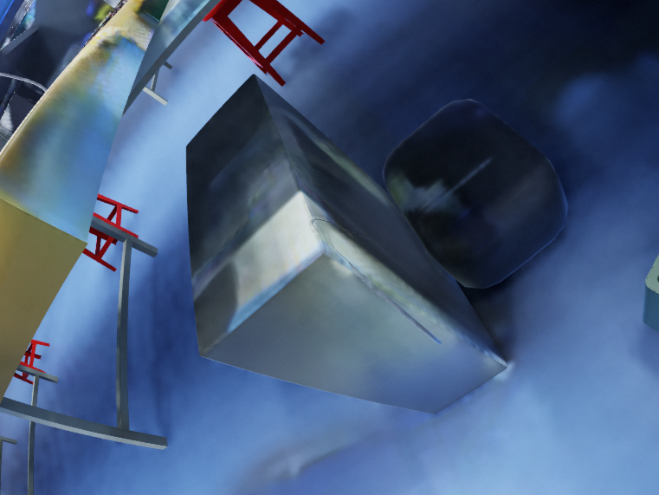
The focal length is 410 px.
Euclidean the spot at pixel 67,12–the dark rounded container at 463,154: 97.4 centimetres
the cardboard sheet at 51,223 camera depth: 10.9 centimetres
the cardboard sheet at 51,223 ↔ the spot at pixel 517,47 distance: 133.3 centimetres
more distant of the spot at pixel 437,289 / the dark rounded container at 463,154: the dark rounded container at 463,154
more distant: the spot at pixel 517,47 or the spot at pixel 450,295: the spot at pixel 517,47
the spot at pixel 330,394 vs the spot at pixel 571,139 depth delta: 15.2 centimetres
